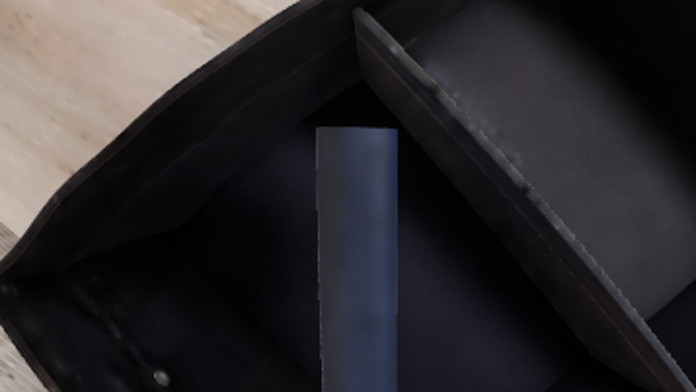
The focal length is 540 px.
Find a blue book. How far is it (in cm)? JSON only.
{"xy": [346, 160], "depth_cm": 13.7}
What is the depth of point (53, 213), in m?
0.21
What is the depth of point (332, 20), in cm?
23.8
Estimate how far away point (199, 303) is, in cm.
38.7
